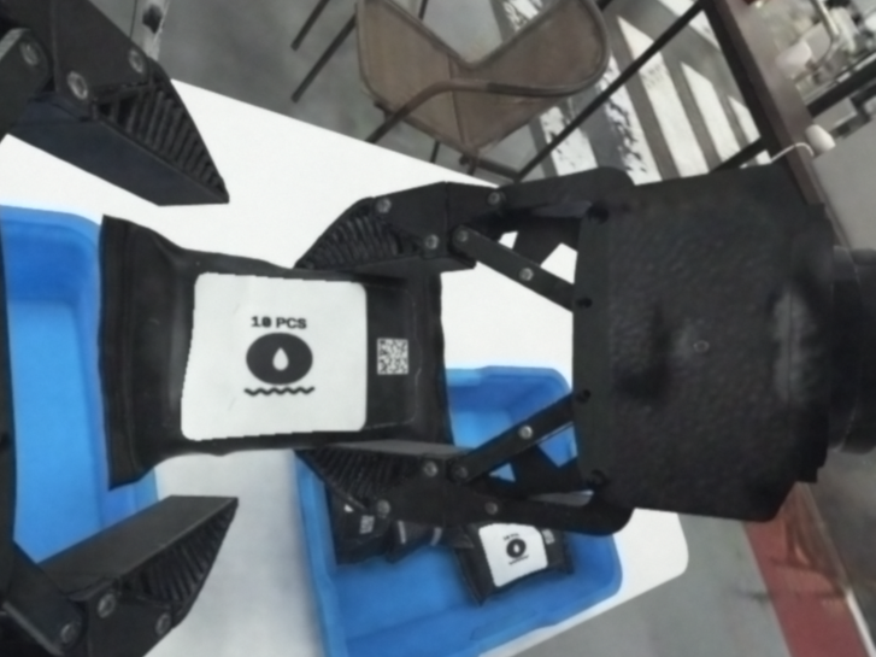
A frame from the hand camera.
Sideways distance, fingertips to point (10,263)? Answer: 20.1 cm to the left
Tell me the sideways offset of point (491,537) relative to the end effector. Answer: 12.0 cm to the right
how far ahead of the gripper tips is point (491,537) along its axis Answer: 26.6 cm
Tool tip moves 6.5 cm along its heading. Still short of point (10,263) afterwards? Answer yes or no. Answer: Yes
